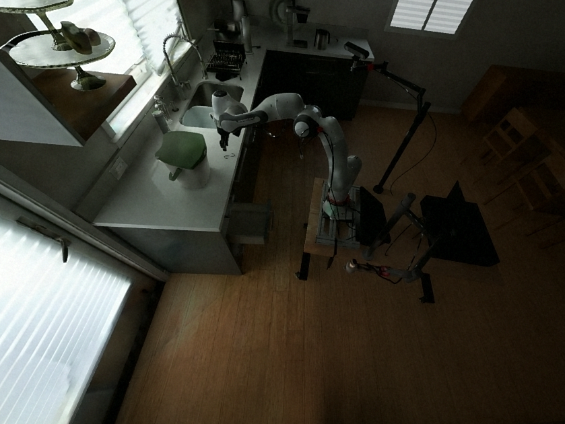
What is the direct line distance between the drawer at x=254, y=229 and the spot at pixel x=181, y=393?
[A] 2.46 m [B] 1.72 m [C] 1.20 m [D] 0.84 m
[C]
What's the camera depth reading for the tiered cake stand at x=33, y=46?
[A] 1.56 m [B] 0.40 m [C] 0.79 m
[C]
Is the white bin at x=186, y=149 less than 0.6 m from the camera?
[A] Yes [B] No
[B]
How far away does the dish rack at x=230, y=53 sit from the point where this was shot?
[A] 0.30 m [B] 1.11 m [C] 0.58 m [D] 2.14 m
[D]
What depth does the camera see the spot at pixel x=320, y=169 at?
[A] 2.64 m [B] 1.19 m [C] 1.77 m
[A]
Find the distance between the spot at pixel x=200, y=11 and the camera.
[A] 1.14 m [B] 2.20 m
[B]
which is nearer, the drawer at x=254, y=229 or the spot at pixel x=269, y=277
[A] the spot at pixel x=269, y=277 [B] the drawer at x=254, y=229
[B]
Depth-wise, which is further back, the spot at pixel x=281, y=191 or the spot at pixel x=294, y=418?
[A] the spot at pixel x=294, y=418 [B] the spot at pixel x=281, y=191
[B]
